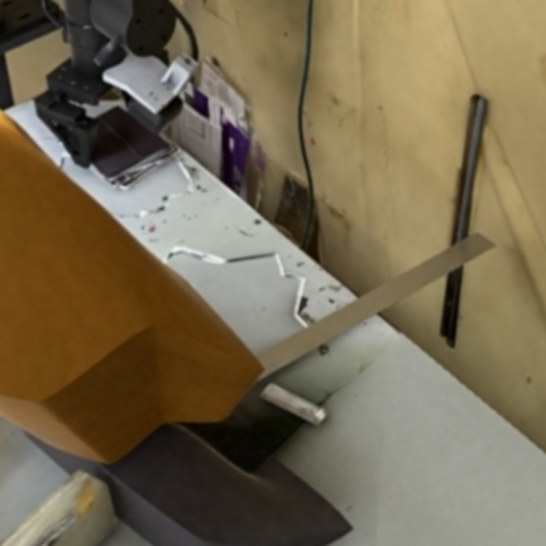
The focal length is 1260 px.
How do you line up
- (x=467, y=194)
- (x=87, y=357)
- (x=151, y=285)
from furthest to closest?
(x=467, y=194) > (x=151, y=285) > (x=87, y=357)

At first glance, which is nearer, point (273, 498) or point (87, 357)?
point (87, 357)

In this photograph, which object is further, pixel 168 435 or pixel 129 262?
pixel 168 435

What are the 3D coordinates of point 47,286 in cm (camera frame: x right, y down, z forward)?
(-15.6, 0.9, 86.3)

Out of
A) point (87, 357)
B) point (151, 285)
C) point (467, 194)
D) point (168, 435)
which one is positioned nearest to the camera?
point (87, 357)

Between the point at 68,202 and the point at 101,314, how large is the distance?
9.7cm

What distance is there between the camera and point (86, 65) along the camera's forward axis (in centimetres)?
121.3

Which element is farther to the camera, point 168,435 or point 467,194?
point 467,194

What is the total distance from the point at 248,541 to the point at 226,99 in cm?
74.8

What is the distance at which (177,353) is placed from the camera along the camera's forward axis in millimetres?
893

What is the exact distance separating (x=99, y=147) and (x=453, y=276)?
0.383m

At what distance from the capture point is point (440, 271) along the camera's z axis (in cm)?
116.2

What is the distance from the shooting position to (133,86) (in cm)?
119.7

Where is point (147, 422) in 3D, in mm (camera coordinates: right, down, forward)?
(-94, 112, 936)

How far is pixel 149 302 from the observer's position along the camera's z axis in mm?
880

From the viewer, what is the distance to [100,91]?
1.203m

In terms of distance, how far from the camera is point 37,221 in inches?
35.01

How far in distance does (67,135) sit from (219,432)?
1.276 feet

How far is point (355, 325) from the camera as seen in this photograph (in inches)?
43.67

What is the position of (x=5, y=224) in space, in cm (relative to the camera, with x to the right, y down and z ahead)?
(-19.0, -3.5, 88.4)

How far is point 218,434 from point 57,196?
9.69 inches

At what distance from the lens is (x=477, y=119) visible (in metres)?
1.162

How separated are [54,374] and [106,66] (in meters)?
0.471
